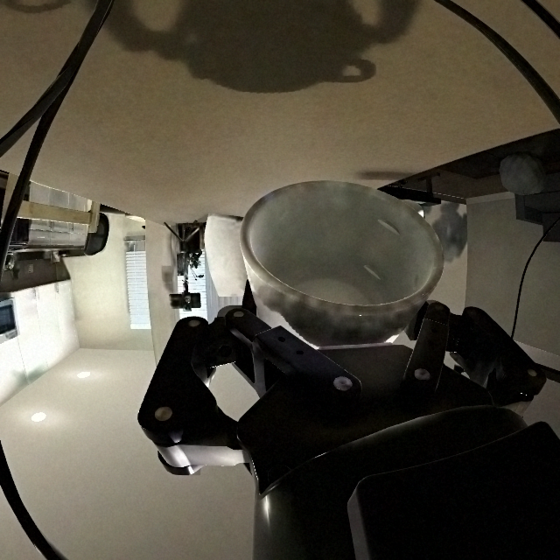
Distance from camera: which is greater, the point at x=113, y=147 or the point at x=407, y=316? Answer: The point at x=113, y=147 is further away.
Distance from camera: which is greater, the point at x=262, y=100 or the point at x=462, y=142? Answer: The point at x=462, y=142 is further away.
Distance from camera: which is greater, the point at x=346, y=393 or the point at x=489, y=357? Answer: The point at x=489, y=357 is further away.
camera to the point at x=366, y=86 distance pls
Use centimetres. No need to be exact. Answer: Close to 17 cm.
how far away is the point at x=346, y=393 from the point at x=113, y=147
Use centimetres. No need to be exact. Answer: Just about 35 cm.
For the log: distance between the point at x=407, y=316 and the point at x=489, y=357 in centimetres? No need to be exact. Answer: Looks like 5 cm.
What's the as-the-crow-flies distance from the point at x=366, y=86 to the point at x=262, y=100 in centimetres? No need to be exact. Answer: Approximately 9 cm.
